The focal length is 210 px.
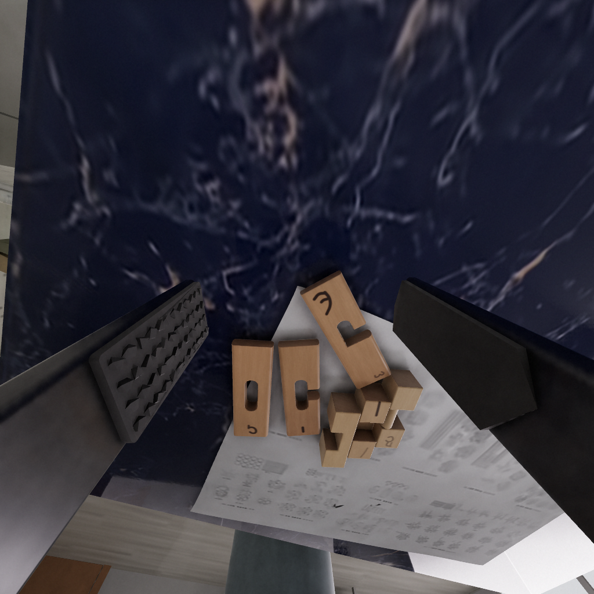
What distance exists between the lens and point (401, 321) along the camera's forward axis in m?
0.090

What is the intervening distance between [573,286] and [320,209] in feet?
0.619

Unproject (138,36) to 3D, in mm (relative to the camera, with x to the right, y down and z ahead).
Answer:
(-72, -118, 96)

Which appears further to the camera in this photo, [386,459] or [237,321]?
[386,459]

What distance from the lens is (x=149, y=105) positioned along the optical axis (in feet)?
0.346

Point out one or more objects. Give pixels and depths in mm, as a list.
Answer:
- light wooden notched block (359, 356): 152 mm
- light wooden slotted block (257, 368): 153 mm

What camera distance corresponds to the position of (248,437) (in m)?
0.193

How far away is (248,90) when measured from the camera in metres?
0.105

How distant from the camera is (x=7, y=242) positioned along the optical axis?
278 millimetres

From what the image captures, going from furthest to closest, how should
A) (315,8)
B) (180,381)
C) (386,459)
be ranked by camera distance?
1. (386,459)
2. (180,381)
3. (315,8)

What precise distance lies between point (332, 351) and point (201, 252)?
115 millimetres

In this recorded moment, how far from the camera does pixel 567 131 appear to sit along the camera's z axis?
4.54 inches

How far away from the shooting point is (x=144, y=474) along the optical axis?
0.211 meters

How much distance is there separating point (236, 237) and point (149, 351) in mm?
90

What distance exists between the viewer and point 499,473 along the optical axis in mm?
226

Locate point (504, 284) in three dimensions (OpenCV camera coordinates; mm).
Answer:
(145, -9, 148)

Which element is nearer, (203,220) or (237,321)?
(203,220)

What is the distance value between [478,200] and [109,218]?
0.218 m
